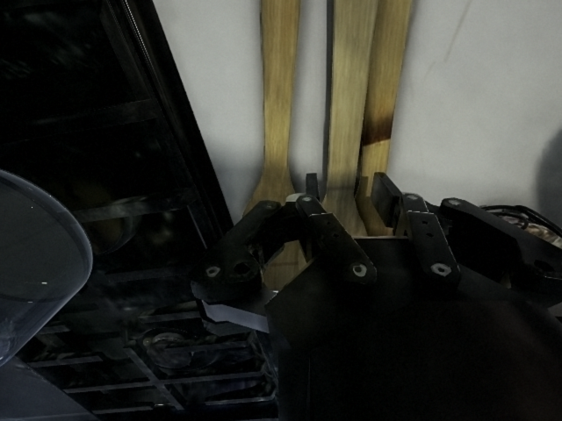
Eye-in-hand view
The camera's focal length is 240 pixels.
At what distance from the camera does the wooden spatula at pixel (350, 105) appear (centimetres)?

15.0 cm.

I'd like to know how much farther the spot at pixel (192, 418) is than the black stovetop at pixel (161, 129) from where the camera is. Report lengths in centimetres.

20.3 cm.

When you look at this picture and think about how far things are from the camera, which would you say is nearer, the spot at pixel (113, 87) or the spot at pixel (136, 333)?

The spot at pixel (113, 87).

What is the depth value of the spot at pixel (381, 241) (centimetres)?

9.6 cm.

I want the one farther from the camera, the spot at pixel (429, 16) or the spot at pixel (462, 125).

The spot at pixel (462, 125).

